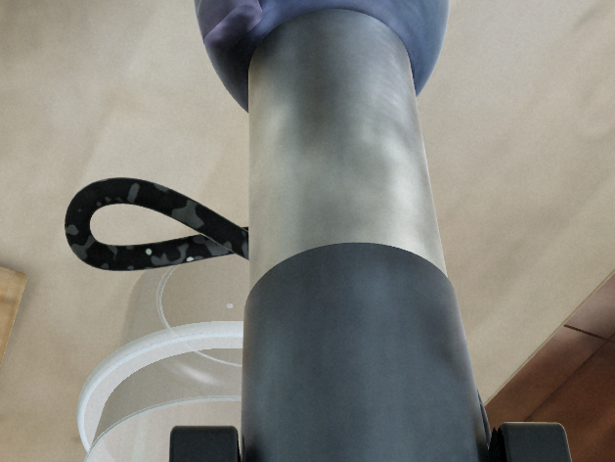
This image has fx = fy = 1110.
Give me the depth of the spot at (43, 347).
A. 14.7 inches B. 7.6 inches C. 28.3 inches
A.
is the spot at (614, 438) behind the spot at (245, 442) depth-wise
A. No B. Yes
B.
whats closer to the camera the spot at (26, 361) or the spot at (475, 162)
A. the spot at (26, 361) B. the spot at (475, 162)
B.
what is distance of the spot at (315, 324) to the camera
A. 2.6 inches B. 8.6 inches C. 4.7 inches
C.
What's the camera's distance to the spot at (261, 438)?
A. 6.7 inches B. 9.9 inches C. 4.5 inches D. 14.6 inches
C.
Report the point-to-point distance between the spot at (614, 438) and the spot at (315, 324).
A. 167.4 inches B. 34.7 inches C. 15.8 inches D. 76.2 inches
D.
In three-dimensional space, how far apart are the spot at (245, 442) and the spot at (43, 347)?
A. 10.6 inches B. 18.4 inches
A.
